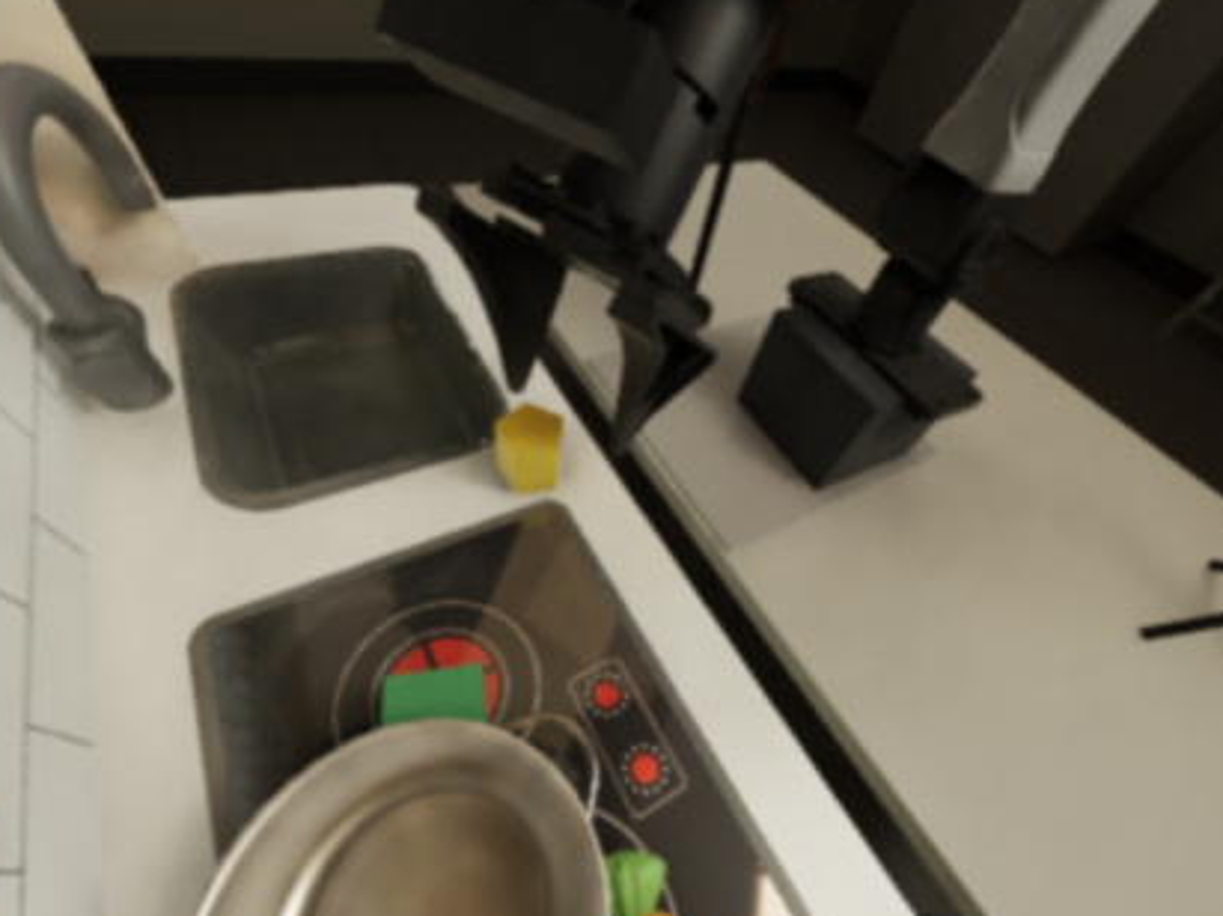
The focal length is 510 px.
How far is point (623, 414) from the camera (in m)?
0.262
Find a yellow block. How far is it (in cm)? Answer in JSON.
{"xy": [525, 435], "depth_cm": 29.2}
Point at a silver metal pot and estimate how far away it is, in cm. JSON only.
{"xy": [441, 905], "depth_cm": 19.6}
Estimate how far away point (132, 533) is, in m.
0.265
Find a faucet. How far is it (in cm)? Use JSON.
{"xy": [138, 370], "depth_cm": 28.9}
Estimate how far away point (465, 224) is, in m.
0.223
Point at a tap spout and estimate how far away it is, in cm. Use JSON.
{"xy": [61, 286], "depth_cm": 25.4}
